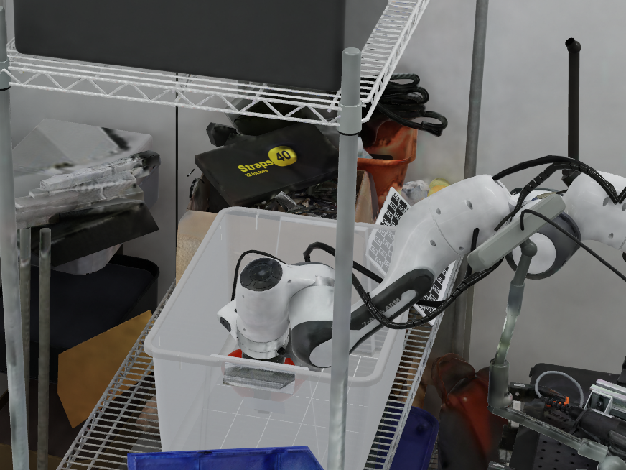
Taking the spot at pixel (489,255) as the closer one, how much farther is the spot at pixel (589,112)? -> Roughly 1.34 metres.
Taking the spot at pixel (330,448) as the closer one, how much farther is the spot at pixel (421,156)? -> Roughly 1.34 metres.
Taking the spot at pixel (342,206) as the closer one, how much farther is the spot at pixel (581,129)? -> Roughly 1.40 metres.
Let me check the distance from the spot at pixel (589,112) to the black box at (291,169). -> I get 0.71 metres.
